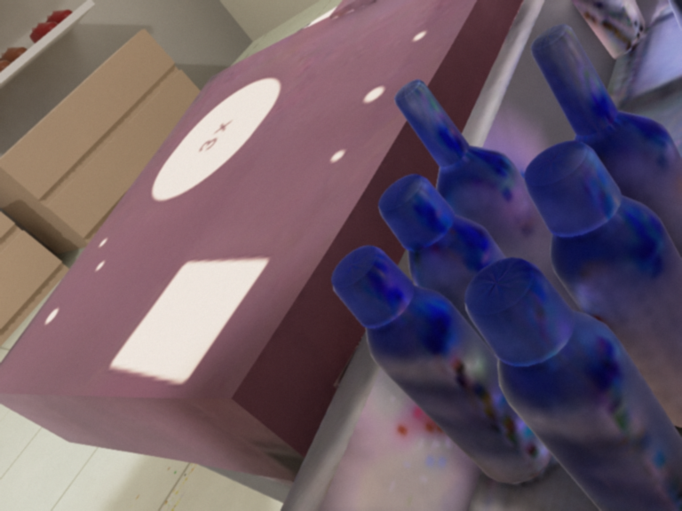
Question: Please tell me the depth of the point at (279, 162) as seen from the camera.
Answer: 30.9 centimetres

Question: Please tell me the depth of the point at (277, 471) as seen from the camera.
Answer: 23.6 centimetres

Question: Please tell me the depth of the point at (39, 344) as seen from the camera.
Answer: 34.9 centimetres

